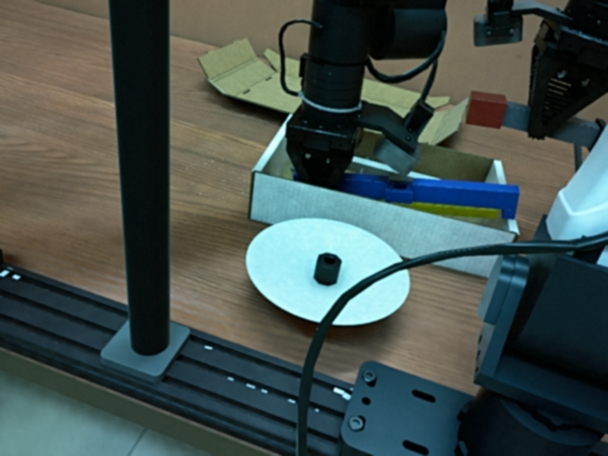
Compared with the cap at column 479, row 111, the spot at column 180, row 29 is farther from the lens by 56cm.
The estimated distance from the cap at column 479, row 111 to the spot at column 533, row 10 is 10cm.
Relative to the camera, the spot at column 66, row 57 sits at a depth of 87cm.
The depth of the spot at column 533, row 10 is 44cm.
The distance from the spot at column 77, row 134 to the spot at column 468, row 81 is 68cm.
